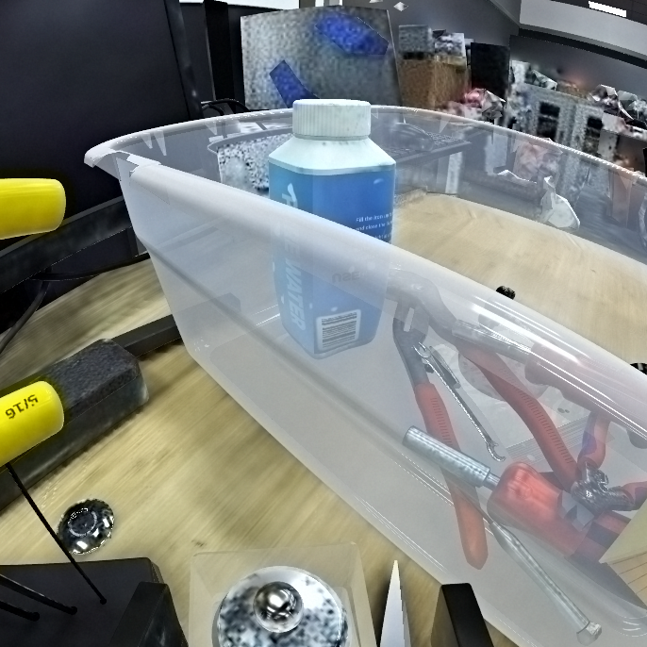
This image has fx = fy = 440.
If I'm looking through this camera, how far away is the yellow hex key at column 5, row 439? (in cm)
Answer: The yellow hex key at column 5, row 439 sits about 7.1 cm away.
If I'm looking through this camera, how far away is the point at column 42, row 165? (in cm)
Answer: The point at column 42, row 165 sits about 24.2 cm away.
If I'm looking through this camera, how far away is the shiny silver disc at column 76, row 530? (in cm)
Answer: The shiny silver disc at column 76, row 530 sits about 16.4 cm away.
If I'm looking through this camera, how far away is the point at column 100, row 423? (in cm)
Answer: The point at column 100, row 423 sits about 21.4 cm away.
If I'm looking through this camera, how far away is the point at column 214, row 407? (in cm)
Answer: The point at column 214, row 407 sits about 23.9 cm away.
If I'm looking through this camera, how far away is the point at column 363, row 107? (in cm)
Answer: The point at column 363, row 107 sits about 20.8 cm away.
